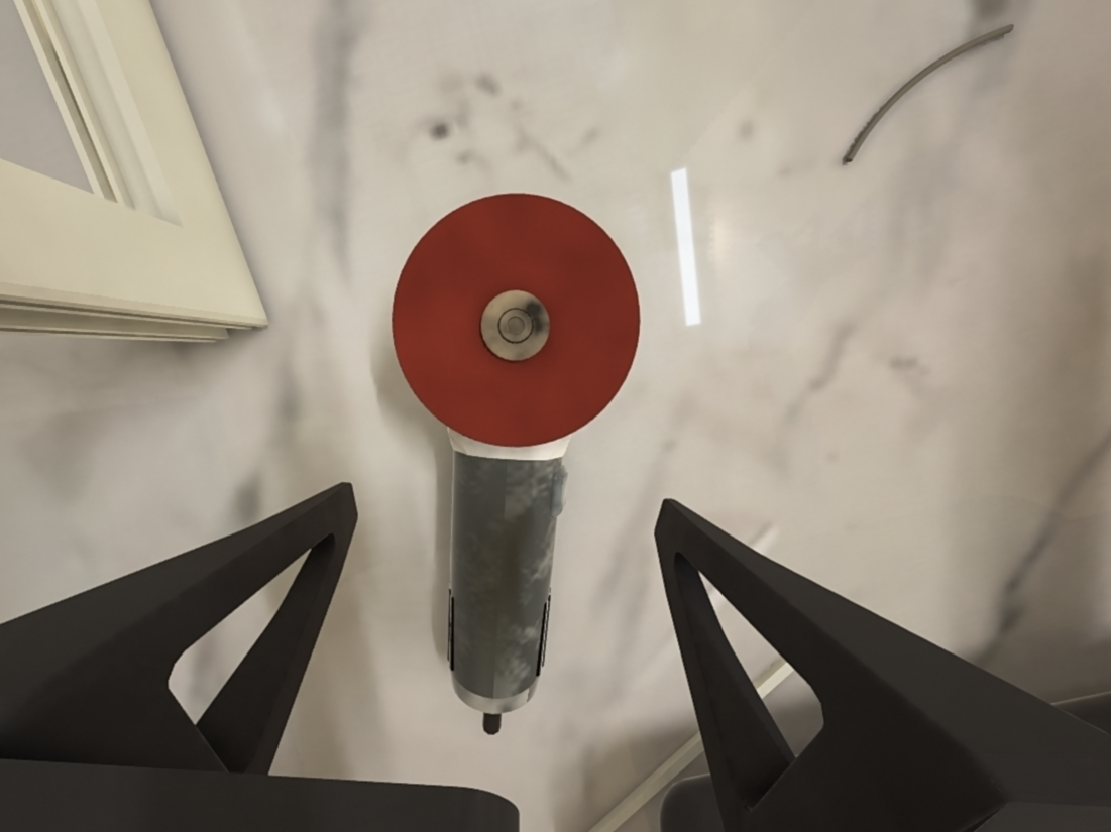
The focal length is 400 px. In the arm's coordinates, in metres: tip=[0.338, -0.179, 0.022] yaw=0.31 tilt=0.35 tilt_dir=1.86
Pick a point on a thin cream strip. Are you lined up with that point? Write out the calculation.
Thin cream strip: pixel (677, 759)
Going straight down, the gripper lands at: (509, 446)
Offset right in the image ≈ 0.131 m
Offset up in the image ≈ -0.239 m
Image right, in the arm's axes = (cos(yaw), sin(yaw)) = (cos(0.31), sin(0.31)) = (0.952, 0.305)
Image up, in the arm's axes = (-sin(yaw), cos(yaw)) = (-0.305, 0.952)
Move = offset right × image right + offset up × image up = 0.131 × (0.952, 0.305) + (-0.239) × (-0.305, 0.952) = (0.198, -0.188) m
Target = tip + move = (0.338, -0.179) + (0.198, -0.188) = (0.536, -0.367) m
Length of the move = √(0.198² + (-0.188)²) = 0.273 m
Lined up (within 0.02 m)? 0.273 ≥ 0.02, so no
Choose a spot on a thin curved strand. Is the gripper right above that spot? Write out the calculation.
Thin curved strand: pixel (855, 148)
Going straight down, the gripper lands at: (509, 446)
Offset right in the image ≈ 0.187 m
Offset up in the image ≈ 0.167 m
Image right, in the arm's axes = (cos(yaw), sin(yaw)) = (cos(0.31), sin(0.31)) = (0.952, 0.305)
Image up, in the arm's axes = (-sin(yaw), cos(yaw)) = (-0.305, 0.952)
Move = offset right × image right + offset up × image up = 0.187 × (0.952, 0.305) + 0.167 × (-0.305, 0.952) = (0.127, 0.216) m
Target = tip + move = (0.338, -0.179) + (0.127, 0.216) = (0.465, 0.037) m
Length of the move = √(0.127² + 0.216²) = 0.251 m
Lined up (within 0.02 m)? 0.251 ≥ 0.02, so no
